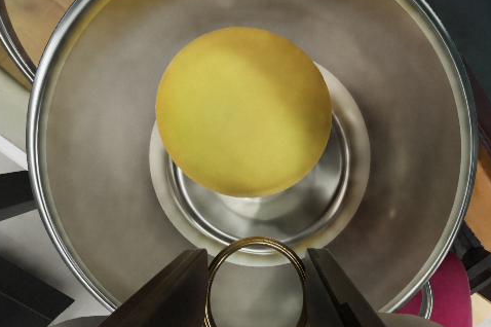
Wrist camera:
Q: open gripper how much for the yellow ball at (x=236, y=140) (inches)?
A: Around 2.1 inches
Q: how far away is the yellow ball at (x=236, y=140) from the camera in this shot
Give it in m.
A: Around 0.051 meters
